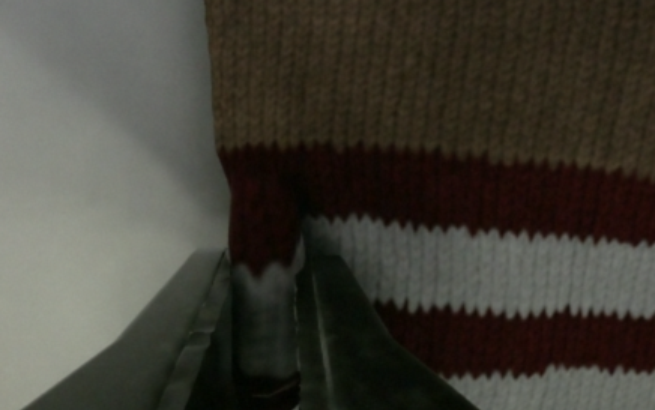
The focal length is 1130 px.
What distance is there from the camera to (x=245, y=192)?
139 mm

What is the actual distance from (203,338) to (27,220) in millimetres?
58

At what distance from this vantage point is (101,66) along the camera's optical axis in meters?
0.145

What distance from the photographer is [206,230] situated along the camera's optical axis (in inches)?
6.30

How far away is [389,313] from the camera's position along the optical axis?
0.144 metres

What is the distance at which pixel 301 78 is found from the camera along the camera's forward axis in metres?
0.134

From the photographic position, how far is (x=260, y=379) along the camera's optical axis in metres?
0.135

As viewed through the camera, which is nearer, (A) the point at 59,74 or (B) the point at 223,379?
(B) the point at 223,379

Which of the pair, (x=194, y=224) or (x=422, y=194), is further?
(x=194, y=224)

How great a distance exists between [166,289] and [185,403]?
33 millimetres

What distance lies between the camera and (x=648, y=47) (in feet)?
0.421

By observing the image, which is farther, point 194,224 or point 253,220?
point 194,224

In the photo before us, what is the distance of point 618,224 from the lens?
139 mm

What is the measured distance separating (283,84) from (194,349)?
0.040m

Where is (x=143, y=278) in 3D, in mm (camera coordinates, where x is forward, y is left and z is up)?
(166, 27, -11)

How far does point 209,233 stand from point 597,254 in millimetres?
54

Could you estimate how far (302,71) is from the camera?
0.134 meters

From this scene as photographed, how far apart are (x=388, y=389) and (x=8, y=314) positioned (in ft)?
0.305

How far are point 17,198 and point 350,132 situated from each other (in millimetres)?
52

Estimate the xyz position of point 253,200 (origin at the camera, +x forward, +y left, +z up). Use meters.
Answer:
(0.138, 0.009, 0.001)

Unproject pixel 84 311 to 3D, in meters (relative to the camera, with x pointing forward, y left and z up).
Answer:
(0.171, 0.037, -0.016)
